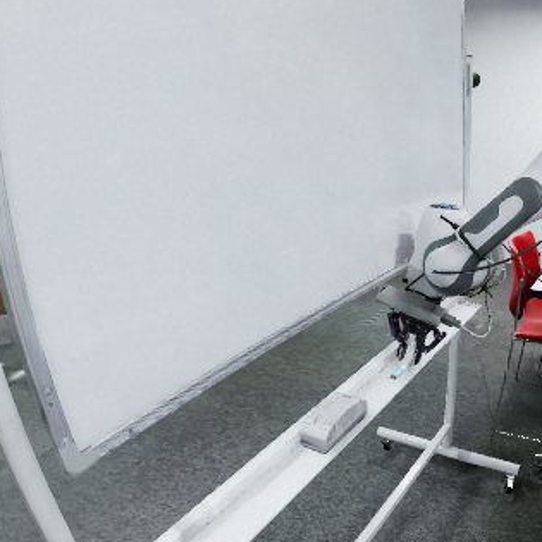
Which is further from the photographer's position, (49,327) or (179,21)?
(179,21)

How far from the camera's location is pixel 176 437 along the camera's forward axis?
6.685 ft

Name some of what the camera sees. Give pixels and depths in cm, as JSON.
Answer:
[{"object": "grey ribbed block", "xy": [343, 415], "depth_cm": 81.7}]

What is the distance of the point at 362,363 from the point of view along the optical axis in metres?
2.51

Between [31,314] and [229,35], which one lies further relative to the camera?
[229,35]

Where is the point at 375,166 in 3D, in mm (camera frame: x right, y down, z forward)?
(188, -199, 916)

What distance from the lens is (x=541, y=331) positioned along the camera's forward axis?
176.8cm

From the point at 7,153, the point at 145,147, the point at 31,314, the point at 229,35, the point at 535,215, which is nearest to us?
the point at 7,153

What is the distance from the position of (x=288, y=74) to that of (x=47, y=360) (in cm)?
49.4

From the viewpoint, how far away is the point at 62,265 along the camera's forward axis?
474 millimetres

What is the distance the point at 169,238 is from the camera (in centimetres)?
57.6

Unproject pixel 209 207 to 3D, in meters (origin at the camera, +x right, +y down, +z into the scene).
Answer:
(-0.077, -0.079, 0.619)

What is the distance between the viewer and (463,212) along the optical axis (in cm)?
88.4

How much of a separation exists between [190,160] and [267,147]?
139 millimetres

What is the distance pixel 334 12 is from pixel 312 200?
1.063ft

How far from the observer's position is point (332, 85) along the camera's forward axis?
788 mm

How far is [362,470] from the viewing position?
1.69 m

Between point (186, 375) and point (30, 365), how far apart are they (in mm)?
214
